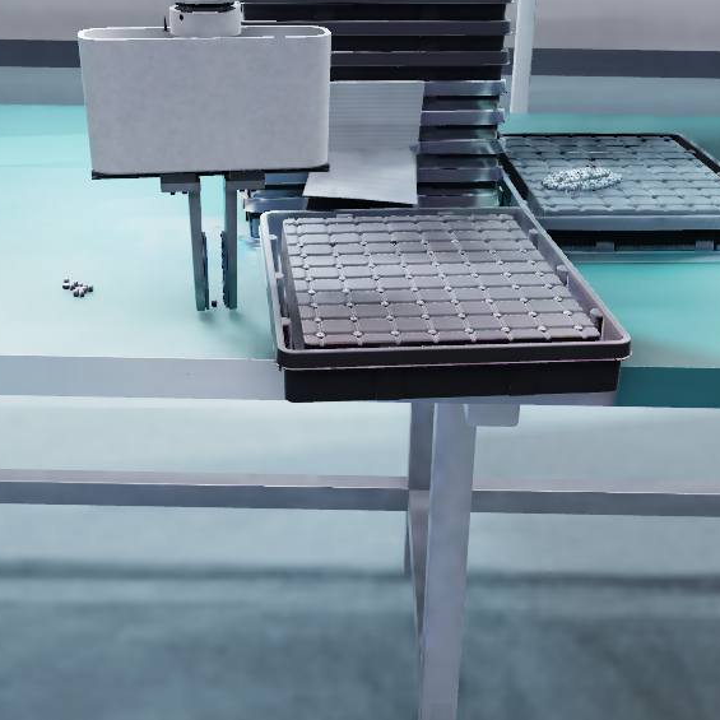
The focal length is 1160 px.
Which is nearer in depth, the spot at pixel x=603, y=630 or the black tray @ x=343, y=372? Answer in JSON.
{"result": "black tray @ x=343, y=372"}
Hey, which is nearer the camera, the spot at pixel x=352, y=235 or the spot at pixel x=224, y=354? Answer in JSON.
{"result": "spot at pixel x=224, y=354"}
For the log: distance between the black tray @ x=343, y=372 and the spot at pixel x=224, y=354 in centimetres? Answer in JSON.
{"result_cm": 10.8}
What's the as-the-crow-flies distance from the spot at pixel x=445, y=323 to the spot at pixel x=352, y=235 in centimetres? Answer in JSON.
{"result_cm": 18.4}
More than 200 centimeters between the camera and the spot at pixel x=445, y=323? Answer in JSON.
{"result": false}
